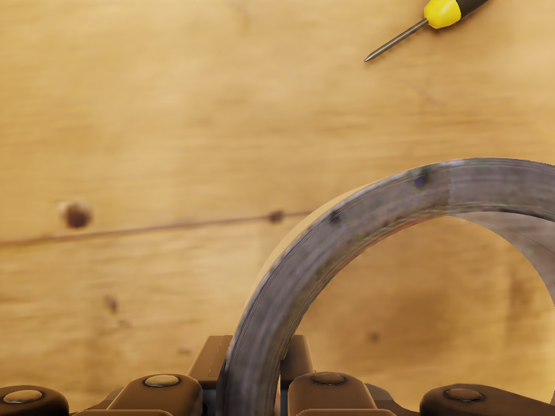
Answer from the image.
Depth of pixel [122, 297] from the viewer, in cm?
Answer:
Close to 20 cm.
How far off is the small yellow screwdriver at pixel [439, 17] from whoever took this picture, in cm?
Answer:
The camera is 19 cm from the small yellow screwdriver at pixel [439, 17].
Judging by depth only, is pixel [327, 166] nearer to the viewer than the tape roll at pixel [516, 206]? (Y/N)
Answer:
N
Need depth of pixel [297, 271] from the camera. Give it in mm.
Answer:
Maybe 108 mm.
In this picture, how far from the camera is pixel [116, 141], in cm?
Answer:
Around 20 cm.
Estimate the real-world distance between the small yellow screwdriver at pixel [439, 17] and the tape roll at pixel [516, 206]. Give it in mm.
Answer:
About 102 mm, straight-line.
